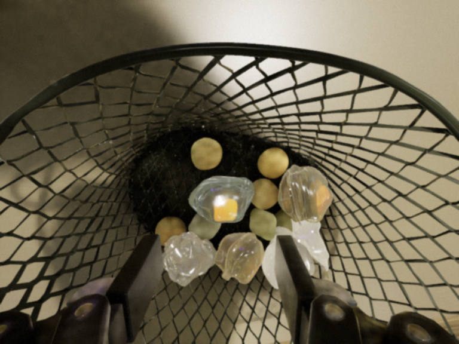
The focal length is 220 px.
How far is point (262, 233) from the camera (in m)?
0.177
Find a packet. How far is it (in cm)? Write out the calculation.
Position in the image: (221, 197)
Opposite edges: (188, 199), (252, 199)
Size in pixels = 252 - 188 = 64 px
True size ≈ 4.8 cm
Distance from the camera = focal length · true size / size in pixels = 220 · 4.8 / 64 = 16.5 cm
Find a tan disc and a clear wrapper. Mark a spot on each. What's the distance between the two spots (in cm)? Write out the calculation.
Tan disc: at (263, 188), depth ≈ 16.9 cm
Clear wrapper: at (189, 248), depth ≈ 16.9 cm
Difference across the image ≈ 7.4 cm
Depth difference = 16.9 - 16.9 = 0.0 cm
Straight-line distance = √(difference across the image² + depth difference²) = √(7.4² + 0.0²) = 7.4 cm
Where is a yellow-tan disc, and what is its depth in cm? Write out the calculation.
Position in the image: (201, 152)
Opposite edges: (190, 154), (222, 154)
Size in pixels = 222 - 190 = 32 px
True size ≈ 2.3 cm
Distance from the camera = focal length · true size / size in pixels = 220 · 2.3 / 32 = 15.8 cm
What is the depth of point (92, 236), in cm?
13.5
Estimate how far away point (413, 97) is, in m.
0.065
